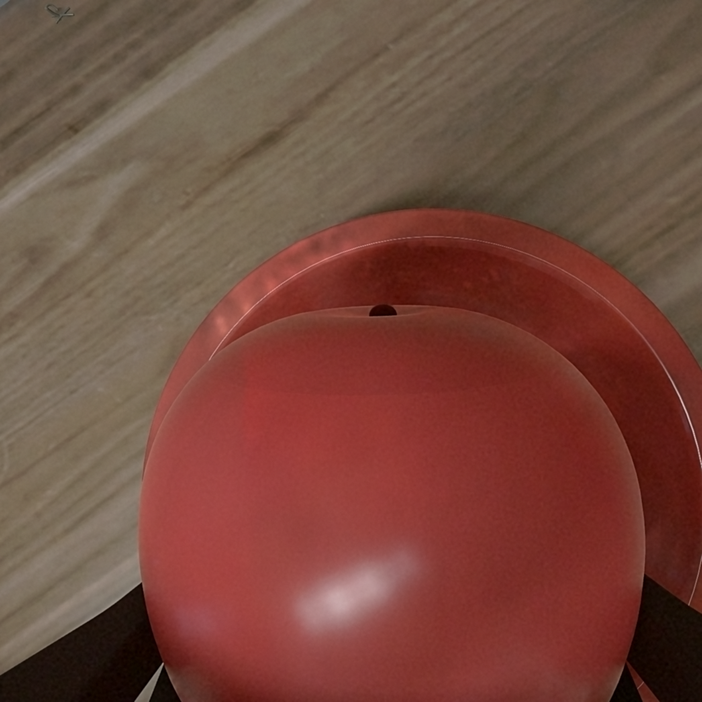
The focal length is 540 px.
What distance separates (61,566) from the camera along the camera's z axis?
8.32 inches

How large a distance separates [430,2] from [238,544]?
22.4 centimetres

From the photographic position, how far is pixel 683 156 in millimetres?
204

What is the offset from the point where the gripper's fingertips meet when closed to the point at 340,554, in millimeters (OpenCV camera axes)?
(-8, -20, -59)

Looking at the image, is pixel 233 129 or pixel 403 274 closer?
pixel 403 274

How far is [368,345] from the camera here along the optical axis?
0.065 meters

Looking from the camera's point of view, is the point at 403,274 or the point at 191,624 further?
the point at 403,274

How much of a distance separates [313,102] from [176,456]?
0.183m

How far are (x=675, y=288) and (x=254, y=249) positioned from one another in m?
0.160

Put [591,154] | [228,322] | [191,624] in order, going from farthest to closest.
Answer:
[591,154] > [228,322] > [191,624]

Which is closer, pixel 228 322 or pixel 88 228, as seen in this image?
pixel 228 322

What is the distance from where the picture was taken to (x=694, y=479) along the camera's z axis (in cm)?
14.9

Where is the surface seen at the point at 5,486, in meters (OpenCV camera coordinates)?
(-0.136, 0.053, 0.214)

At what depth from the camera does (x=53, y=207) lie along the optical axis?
217 mm

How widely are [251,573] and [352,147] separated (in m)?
0.186

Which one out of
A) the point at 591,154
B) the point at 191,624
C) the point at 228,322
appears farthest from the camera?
the point at 591,154

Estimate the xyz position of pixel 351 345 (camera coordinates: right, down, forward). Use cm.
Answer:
(0.0, -0.1, 6.5)

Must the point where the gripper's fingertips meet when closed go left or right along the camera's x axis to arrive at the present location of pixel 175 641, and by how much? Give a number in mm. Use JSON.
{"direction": "left", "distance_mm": 28}

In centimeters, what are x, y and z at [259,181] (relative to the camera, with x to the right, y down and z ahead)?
(-3.6, -6.6, 21.2)

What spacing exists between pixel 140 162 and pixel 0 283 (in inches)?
2.93

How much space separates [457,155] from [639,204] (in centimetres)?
7.1

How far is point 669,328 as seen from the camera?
0.148 meters

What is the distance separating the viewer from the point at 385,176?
0.210m

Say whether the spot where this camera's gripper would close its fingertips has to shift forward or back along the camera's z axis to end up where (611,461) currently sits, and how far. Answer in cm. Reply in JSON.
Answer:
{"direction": "back", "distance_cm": 4.7}

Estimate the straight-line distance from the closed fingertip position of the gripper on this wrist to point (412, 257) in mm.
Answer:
85

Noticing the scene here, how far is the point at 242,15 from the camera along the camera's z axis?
215 mm

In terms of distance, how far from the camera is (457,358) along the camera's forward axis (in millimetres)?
63
